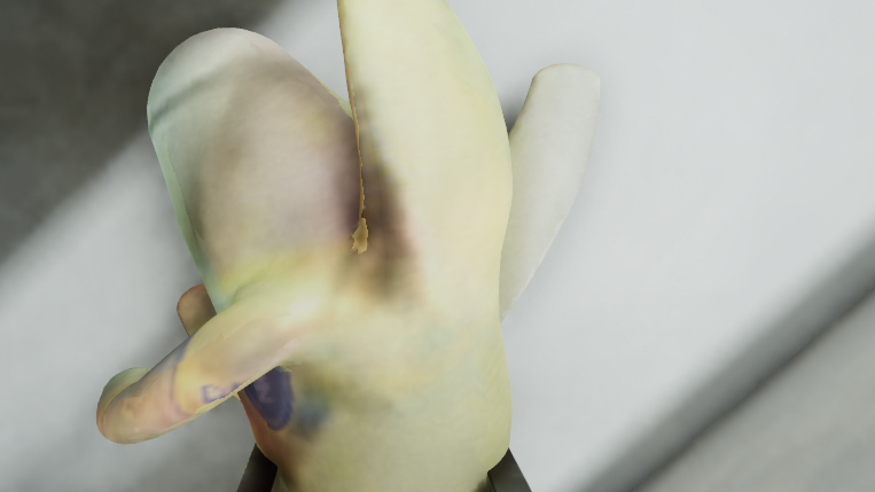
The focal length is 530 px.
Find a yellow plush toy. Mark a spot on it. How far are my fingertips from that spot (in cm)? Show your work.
Where the fingertips would meet: pixel (379, 461), depth ≈ 11.9 cm
Yellow plush toy: pixel (414, 212), depth ≈ 8.0 cm
Ahead = object depth - fingertip depth = 8.0 - 11.9 = -3.9 cm
Right of the fingertips ≈ 0.5 cm
Down from the fingertips ≈ -4.9 cm
Total distance = sqrt(ahead^2 + right^2 + down^2) = sqrt((-3.9)^2 + 0.5^2 + (-4.9)^2) = 6.3 cm
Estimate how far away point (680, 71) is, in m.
0.152
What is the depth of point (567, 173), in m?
0.128
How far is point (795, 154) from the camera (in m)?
0.154
